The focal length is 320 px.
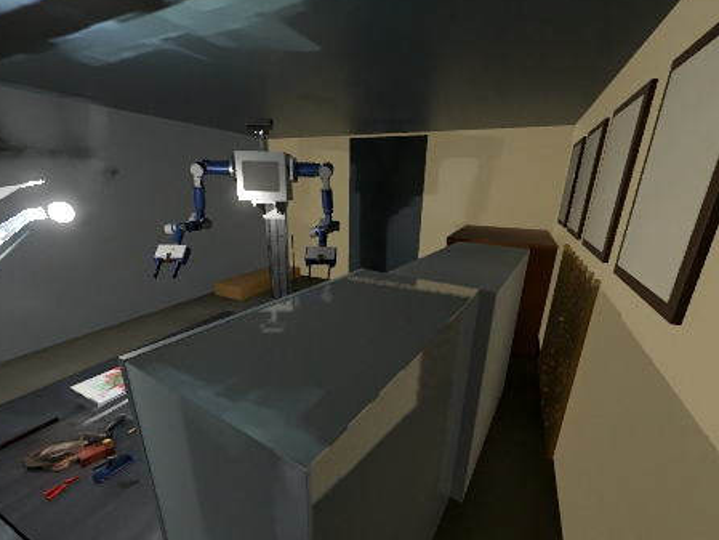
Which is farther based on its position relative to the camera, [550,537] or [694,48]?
[550,537]

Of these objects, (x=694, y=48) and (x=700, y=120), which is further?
(x=694, y=48)

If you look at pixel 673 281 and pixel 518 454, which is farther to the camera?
pixel 518 454

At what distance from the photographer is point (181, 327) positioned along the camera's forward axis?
279.8 centimetres

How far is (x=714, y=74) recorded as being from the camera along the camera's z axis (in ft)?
2.26

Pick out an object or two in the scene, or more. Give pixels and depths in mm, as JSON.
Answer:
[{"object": "crumpled wrapping", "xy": [69, 451], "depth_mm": 1401}]

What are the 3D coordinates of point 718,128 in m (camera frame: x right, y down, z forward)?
(0.672, -0.259, 0.634)

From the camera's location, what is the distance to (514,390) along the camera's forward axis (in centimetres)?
200.0

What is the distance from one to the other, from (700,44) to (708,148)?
0.33m

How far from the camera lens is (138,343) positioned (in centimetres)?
249.4

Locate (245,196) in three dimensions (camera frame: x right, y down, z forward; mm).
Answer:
(-668, -414, 1932)

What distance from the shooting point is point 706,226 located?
612 mm

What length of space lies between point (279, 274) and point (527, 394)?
181.4 centimetres

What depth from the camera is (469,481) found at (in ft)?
4.38

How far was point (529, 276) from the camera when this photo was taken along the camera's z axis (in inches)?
91.87

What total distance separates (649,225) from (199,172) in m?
2.02

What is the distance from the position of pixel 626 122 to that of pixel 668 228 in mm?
739

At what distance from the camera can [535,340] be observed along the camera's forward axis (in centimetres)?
239.6
